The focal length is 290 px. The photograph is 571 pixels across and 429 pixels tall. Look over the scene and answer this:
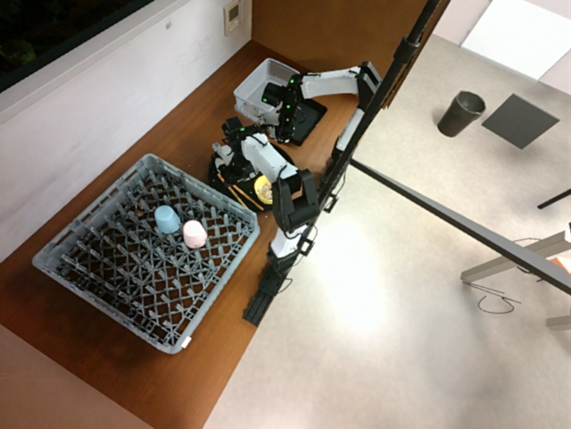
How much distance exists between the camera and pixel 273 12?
141.5cm

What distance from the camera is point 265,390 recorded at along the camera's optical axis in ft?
4.881

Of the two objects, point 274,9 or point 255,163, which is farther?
point 274,9

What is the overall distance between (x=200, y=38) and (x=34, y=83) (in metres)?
0.681

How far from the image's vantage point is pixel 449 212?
3.936 ft

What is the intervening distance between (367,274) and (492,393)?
0.930m

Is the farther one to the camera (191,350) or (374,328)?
(374,328)

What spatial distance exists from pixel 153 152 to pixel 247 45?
847mm

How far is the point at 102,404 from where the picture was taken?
722 mm

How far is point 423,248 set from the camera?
2006 mm

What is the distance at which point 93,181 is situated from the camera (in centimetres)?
107.6

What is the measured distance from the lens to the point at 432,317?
5.870ft

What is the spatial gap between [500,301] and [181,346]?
2031mm

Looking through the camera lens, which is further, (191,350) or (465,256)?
(465,256)

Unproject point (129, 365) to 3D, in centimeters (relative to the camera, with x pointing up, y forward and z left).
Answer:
(-43.5, 83.3, 45.1)

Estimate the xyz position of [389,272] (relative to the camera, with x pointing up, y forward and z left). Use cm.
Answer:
(-37.7, 188.7, -68.1)

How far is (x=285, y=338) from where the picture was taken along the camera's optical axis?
1.614m

